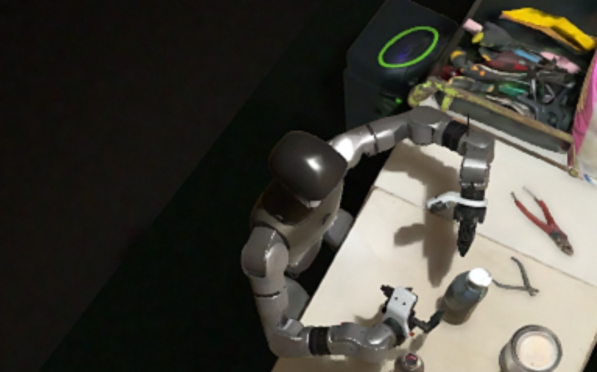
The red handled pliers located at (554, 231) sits 1.76 metres from the camera.
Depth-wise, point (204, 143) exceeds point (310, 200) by 1.47 metres.
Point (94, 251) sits 2.65 metres from the camera.
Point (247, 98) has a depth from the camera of 2.87 metres.
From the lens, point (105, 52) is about 3.02 metres away.
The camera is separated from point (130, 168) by 2.78 metres.
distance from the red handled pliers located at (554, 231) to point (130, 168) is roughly 1.62 metres
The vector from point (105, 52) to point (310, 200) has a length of 1.96 metres.
